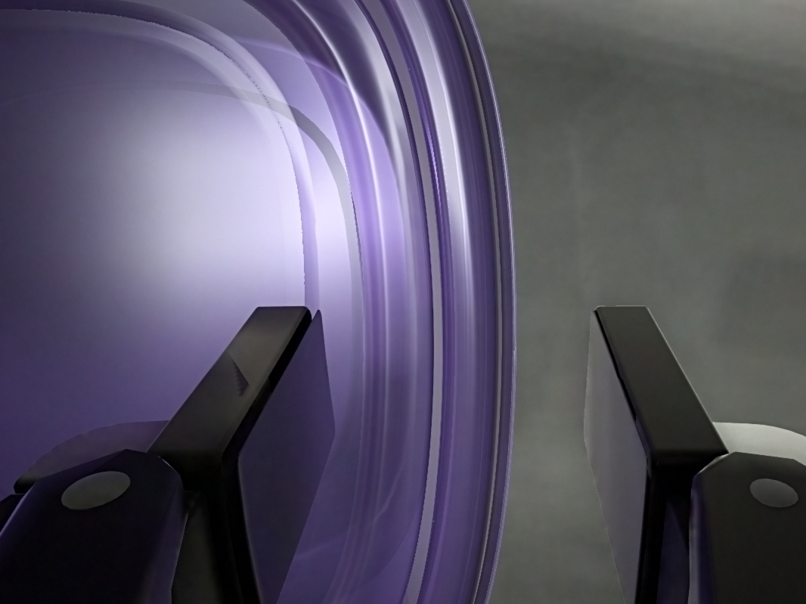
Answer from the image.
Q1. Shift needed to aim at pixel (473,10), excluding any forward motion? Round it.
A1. 0 cm right, 5 cm up.

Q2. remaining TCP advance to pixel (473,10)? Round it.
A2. 8 cm.

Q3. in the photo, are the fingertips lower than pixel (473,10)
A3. Yes.

